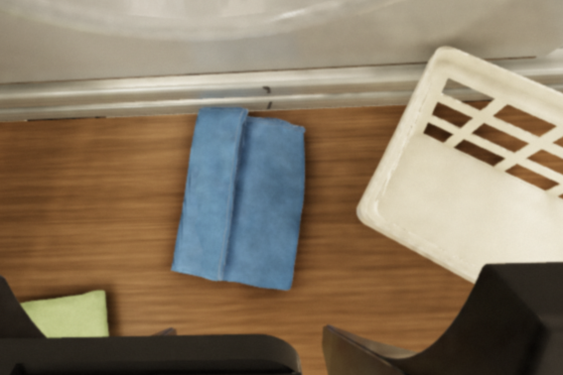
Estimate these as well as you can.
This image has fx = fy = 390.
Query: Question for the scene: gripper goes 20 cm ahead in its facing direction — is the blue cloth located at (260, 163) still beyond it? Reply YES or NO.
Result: NO
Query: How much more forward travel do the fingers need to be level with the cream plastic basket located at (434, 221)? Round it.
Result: about 9 cm
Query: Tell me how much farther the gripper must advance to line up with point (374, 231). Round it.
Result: about 8 cm
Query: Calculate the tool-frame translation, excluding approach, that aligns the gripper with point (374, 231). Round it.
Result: right: 8 cm / down: 1 cm
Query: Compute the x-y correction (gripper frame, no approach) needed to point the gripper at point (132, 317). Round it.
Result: left: 7 cm / down: 5 cm
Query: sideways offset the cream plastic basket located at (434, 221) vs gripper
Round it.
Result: right: 11 cm
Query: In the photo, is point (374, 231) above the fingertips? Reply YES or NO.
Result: YES
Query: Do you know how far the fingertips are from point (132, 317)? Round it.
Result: about 10 cm
